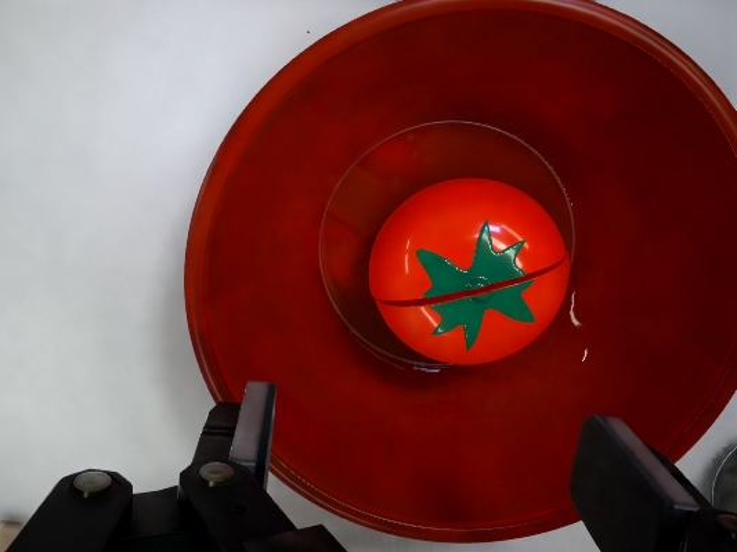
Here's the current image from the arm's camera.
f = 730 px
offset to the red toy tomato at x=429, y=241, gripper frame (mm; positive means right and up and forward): 8, 29, 53
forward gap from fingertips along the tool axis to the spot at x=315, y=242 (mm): 95
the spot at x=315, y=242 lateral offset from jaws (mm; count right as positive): -25
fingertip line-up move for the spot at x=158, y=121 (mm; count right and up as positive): -79, 60
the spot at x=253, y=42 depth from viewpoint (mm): 242
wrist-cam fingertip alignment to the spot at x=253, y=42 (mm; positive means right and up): -46, 85
